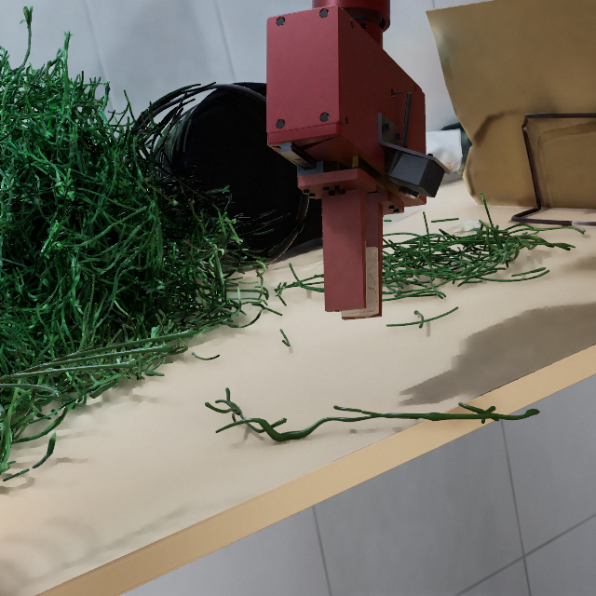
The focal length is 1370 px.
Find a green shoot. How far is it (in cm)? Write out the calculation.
Position in the image: (46, 366)
Endpoints: (42, 365), (171, 347)
Size in the image = sqrt((171 - 42)^2 + (365 - 347)^2) = 130 px
Real size: about 6.2 cm
Distance from the camera = focal length * real size / size in the image = 1370 * 6.2 / 130 = 65.3 cm
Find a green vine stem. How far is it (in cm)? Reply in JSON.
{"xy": [490, 414], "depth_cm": 71.9}
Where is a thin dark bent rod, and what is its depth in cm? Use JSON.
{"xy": [591, 223], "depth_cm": 114.7}
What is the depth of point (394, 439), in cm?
72.3
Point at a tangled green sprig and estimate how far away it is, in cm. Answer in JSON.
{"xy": [39, 93], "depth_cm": 100.5}
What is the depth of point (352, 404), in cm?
78.8
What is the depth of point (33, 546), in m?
0.661
